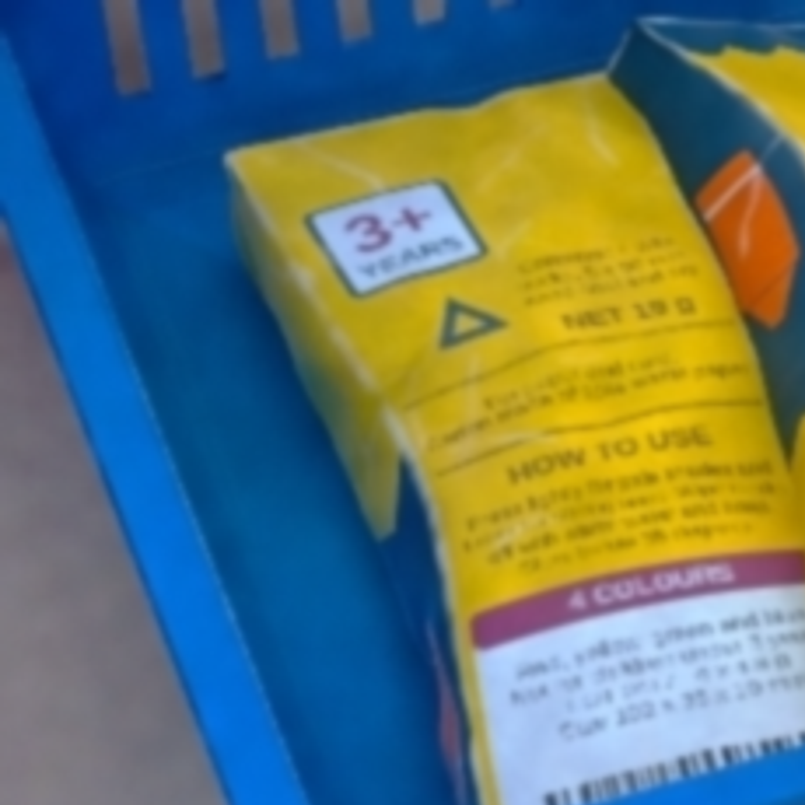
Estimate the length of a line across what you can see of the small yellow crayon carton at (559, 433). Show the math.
True span ≈ 3.6 cm
Edges: (361, 510), (755, 358)
Span in pixels = √((755 - 361)² + (510 - 358)²) = 422 px
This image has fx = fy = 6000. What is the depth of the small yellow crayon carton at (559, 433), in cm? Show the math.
Distance from the camera = focal length · true span / span in pixels = 6000 · 3.6 / 422 = 51.2 cm
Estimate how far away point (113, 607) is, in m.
0.513
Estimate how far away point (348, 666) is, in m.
0.506
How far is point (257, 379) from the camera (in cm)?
53.0
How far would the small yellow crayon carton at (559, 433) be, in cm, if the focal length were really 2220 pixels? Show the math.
Distance from the camera = focal length · true span / span in pixels = 2220 · 3.6 / 422 = 18.9 cm
